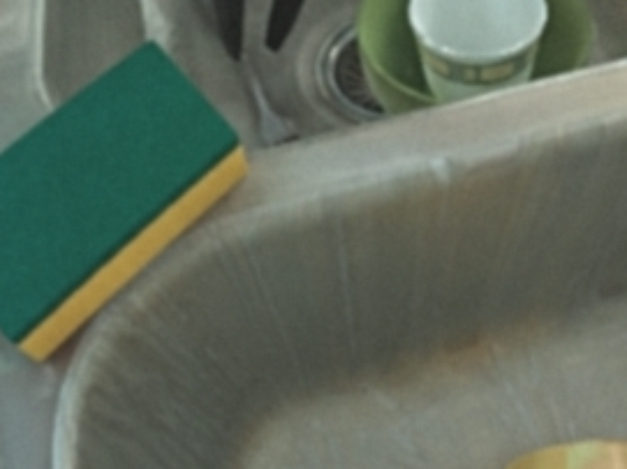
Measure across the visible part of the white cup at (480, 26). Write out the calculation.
Physical size ≈ 8.3 cm
Endpoints: (416, 43), (545, 11)
Apparent size = √((545 - 416)² + (43 - 11)²) = 133 px
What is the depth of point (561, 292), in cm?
37.8
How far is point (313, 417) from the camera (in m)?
0.358
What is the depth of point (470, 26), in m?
0.481
